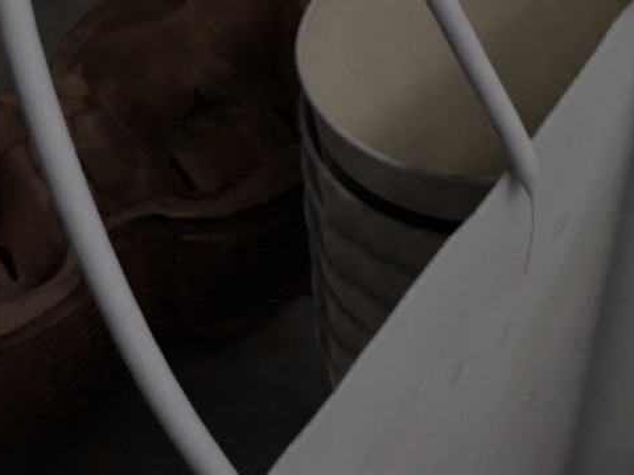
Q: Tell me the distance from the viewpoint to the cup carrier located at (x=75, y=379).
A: 485 mm
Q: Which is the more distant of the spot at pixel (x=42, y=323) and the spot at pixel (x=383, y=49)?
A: the spot at pixel (x=42, y=323)
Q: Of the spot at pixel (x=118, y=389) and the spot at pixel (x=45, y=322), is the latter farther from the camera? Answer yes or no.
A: no
